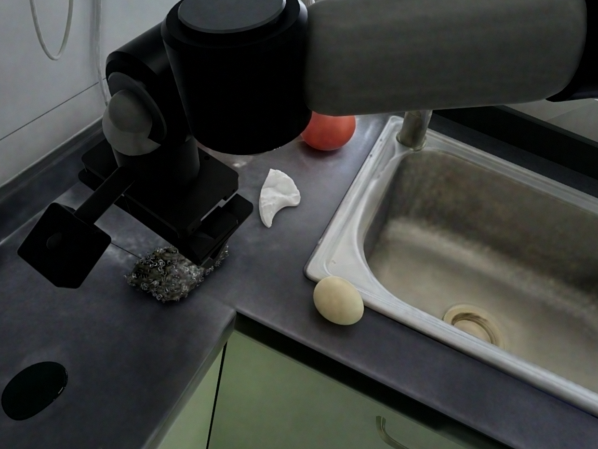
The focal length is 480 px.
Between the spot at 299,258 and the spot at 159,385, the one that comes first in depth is the spot at 159,385.
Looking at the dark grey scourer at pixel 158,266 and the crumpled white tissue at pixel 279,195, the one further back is the crumpled white tissue.
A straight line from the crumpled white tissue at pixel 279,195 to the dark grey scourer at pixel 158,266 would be 17.4 cm long.
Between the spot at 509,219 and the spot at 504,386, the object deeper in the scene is the spot at 509,219.
